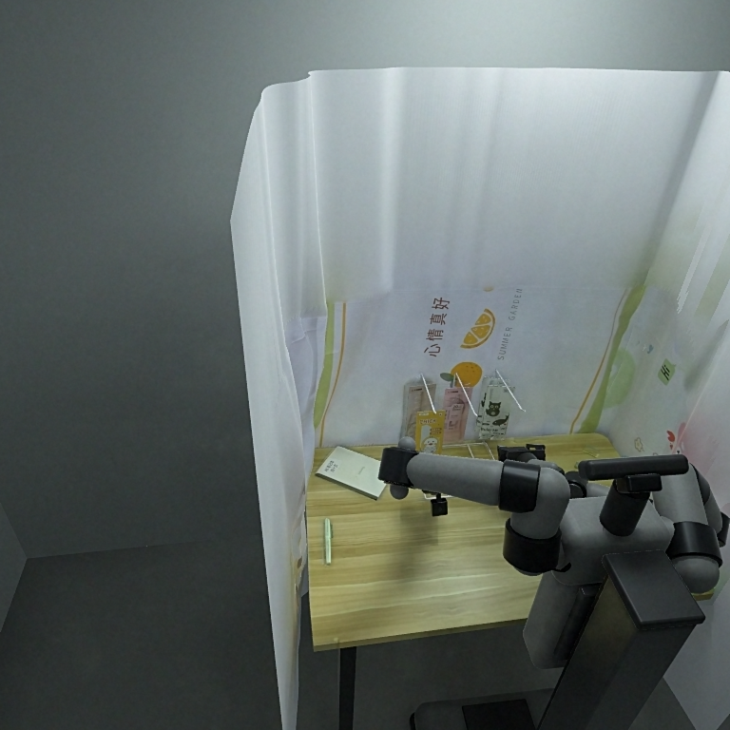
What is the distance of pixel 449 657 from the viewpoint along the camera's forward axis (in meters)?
2.089

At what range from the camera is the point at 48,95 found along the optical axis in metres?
1.440

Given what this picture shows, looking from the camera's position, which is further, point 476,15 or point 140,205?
point 140,205

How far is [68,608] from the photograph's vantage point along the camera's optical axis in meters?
2.189

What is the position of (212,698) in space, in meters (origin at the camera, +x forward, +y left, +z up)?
(1.950, 0.502, -1.096)

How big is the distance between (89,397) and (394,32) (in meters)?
1.445

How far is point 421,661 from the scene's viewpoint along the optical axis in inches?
81.66

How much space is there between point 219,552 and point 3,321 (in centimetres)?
120.4

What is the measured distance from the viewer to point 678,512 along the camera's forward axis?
1078 millimetres

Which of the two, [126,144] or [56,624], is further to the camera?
[56,624]

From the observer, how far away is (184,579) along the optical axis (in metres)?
2.306

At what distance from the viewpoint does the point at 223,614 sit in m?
2.192

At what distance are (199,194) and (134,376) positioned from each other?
2.188 feet

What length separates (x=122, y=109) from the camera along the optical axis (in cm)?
148.2

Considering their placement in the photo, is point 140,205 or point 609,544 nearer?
point 609,544

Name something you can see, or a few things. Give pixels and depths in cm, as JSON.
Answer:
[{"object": "pale green notebook", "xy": [363, 479], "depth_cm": 175.8}, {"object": "flat cat print package", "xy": [493, 424], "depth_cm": 181.2}]

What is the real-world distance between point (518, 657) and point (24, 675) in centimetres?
169.1

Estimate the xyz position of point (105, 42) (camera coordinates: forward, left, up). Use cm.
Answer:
(139.5, 61.0, 76.0)
